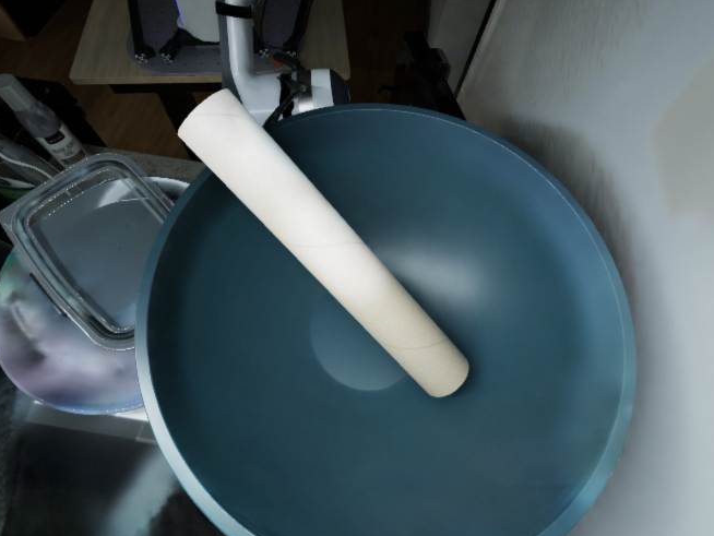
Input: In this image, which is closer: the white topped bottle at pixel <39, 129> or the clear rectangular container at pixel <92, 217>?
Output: clear rectangular container
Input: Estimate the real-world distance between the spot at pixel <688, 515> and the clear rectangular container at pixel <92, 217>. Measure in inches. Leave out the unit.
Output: 19.8
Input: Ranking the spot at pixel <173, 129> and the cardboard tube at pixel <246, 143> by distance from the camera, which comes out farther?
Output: spot at pixel <173, 129>
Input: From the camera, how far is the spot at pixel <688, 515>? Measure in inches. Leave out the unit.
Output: 8.6
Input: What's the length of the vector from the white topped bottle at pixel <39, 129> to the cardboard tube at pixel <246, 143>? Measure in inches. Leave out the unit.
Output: 23.7
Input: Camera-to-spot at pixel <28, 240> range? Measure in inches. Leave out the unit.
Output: 12.2
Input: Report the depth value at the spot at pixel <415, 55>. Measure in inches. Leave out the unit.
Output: 19.4
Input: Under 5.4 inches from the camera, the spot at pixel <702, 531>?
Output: no
